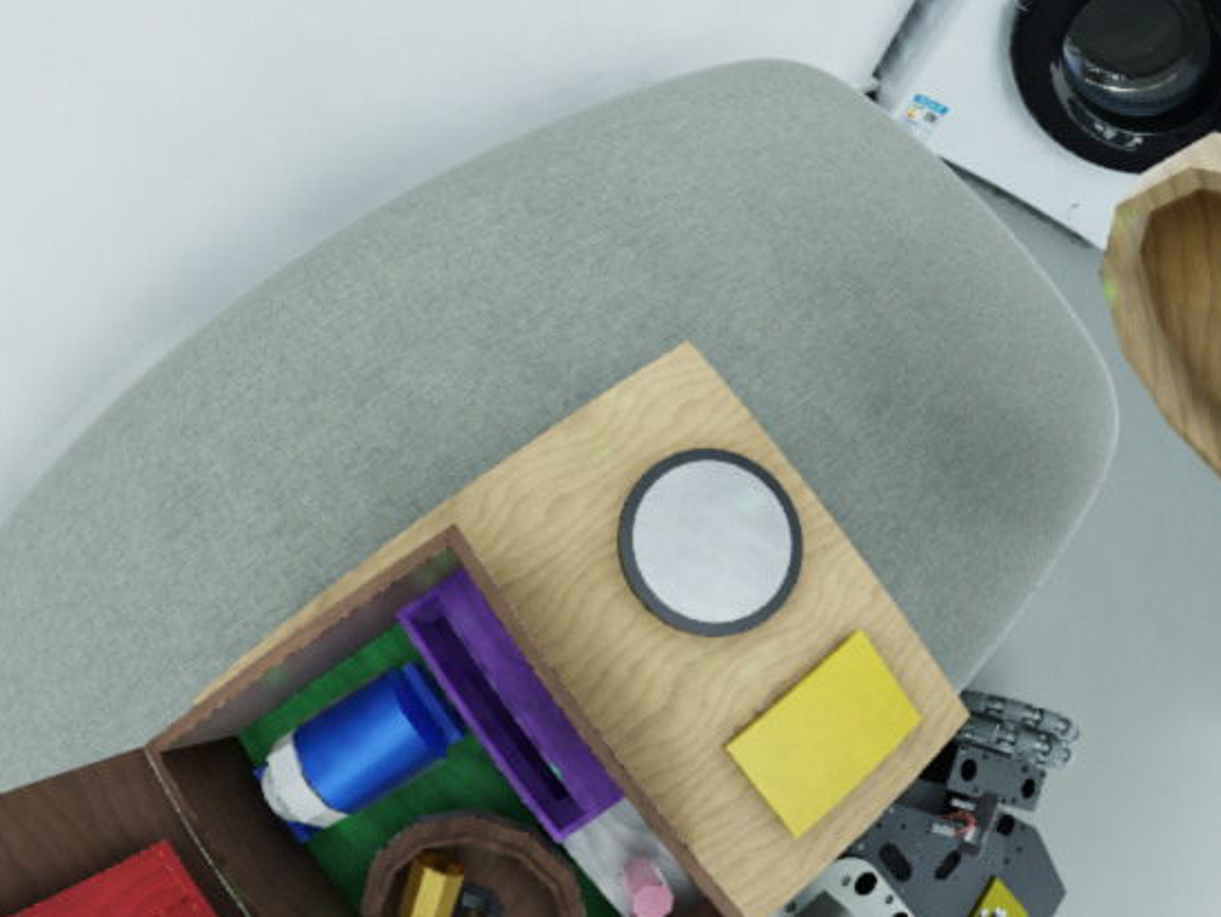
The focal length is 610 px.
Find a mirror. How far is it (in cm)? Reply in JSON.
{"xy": [740, 525], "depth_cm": 22.7}
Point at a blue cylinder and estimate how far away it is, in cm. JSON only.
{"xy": [367, 724], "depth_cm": 14.0}
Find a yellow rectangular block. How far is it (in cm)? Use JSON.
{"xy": [831, 702], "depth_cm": 21.6}
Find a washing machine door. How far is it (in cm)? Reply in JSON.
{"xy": [1131, 83], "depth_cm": 53.9}
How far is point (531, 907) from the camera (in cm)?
15.9
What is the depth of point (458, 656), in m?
0.189
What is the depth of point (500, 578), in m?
0.214
